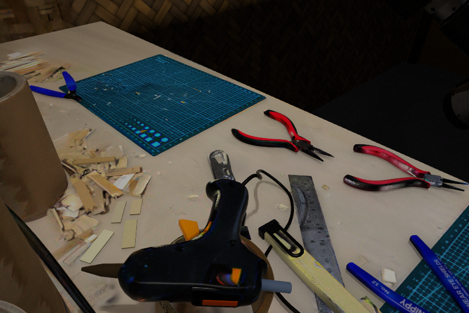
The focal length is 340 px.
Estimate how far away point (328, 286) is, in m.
0.271
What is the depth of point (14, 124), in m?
0.310
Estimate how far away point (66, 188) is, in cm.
39.5
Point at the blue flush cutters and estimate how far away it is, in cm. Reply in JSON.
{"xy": [460, 292], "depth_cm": 26.9}
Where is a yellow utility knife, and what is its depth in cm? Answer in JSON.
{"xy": [327, 293], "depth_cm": 26.6}
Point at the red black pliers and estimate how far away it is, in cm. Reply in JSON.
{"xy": [254, 141], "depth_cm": 44.6}
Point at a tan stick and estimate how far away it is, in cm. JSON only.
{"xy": [130, 229], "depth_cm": 34.1}
